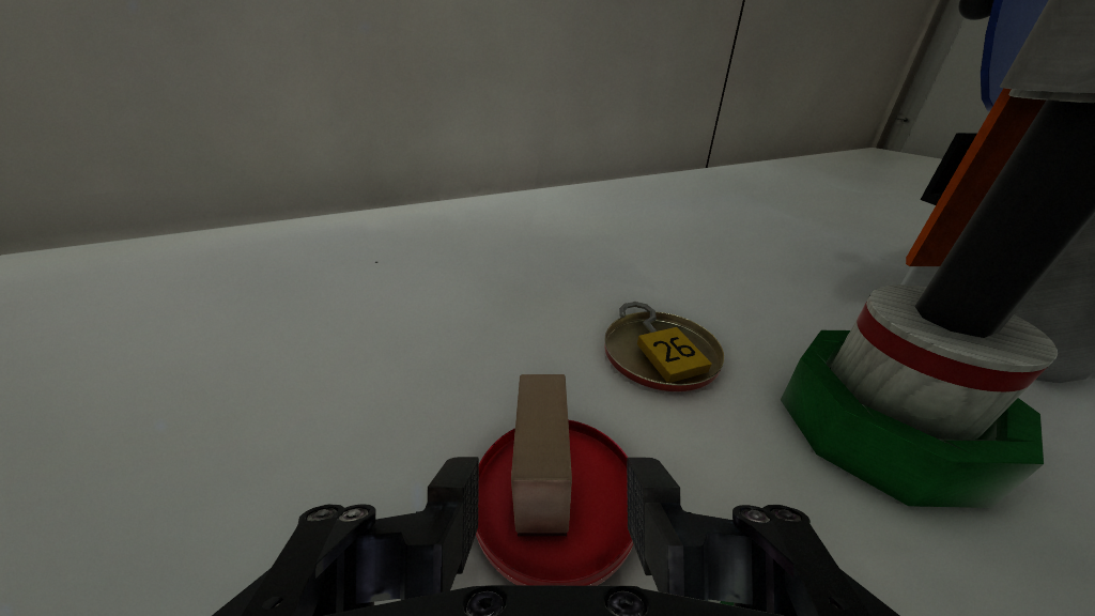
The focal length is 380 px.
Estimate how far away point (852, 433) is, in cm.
15.0
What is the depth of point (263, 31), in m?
0.330
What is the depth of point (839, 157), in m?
0.672
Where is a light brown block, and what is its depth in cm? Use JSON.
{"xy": [548, 403], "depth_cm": 13.3}
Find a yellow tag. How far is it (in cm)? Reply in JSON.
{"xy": [673, 342], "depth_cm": 21.3}
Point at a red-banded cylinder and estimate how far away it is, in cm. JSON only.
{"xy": [958, 335], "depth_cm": 13.5}
